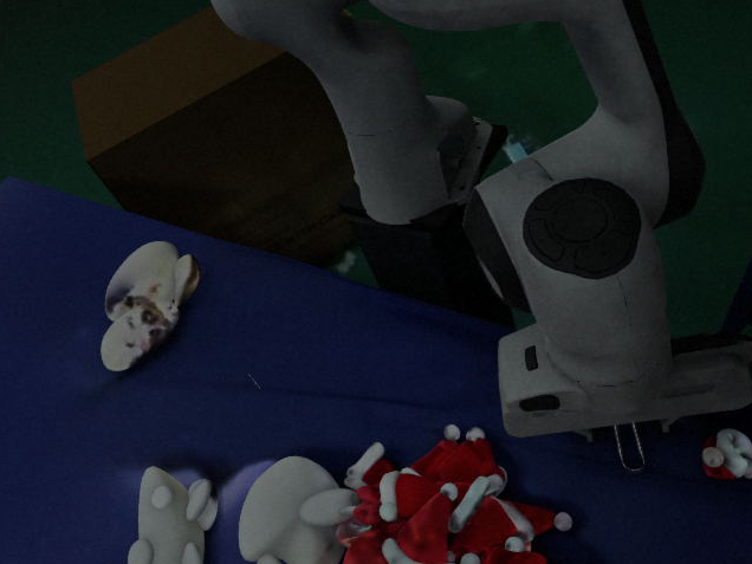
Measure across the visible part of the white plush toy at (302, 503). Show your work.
Physical size: about 10.0 cm
Edges: (282, 559), (317, 463)
Size in the image = sqrt((317 - 282)^2 + (559 - 463)^2) = 102 px
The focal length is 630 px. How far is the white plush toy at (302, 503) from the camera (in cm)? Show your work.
Depth = focal length * physical size / size in the image = 630 * 10.0 / 102 = 61.8 cm
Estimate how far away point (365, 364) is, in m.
0.739
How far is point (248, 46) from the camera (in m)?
1.560
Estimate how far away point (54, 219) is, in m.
1.159
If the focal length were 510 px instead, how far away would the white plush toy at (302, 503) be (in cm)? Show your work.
Depth = focal length * physical size / size in the image = 510 * 10.0 / 102 = 50.0 cm
